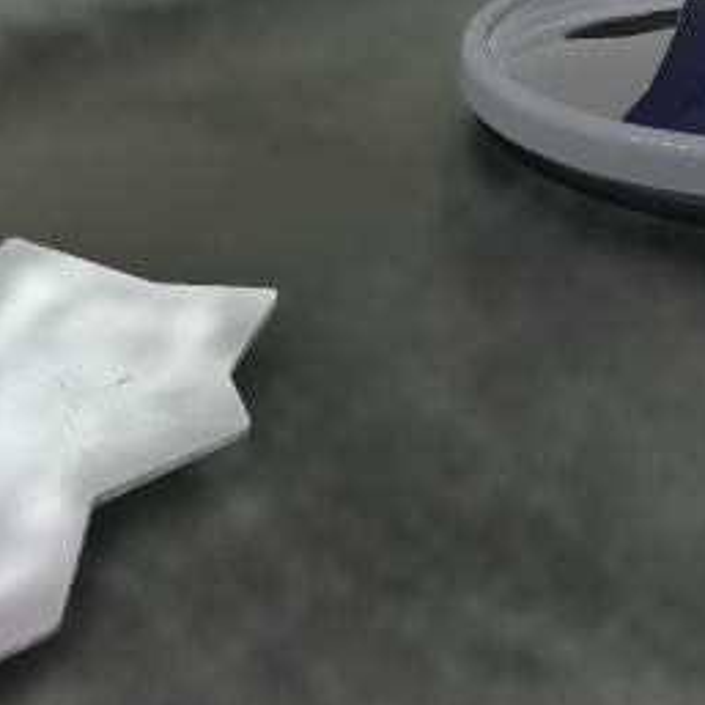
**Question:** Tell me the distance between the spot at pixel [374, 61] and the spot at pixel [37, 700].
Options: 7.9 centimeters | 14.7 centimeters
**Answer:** 14.7 centimeters

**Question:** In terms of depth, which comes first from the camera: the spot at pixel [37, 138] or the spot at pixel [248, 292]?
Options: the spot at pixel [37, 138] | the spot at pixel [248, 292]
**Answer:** the spot at pixel [248, 292]

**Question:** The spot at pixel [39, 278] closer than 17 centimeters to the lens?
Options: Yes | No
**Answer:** Yes

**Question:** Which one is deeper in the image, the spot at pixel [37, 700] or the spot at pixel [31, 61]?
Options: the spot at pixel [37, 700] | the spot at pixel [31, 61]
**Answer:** the spot at pixel [31, 61]

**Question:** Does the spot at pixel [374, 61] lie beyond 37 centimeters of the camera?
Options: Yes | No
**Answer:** No

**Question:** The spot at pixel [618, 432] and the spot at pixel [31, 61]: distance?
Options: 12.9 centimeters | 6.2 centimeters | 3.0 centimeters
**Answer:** 12.9 centimeters

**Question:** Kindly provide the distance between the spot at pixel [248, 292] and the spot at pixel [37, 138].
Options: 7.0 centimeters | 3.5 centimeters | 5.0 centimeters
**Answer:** 7.0 centimeters

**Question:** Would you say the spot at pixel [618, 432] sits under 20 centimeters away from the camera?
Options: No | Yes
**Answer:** Yes

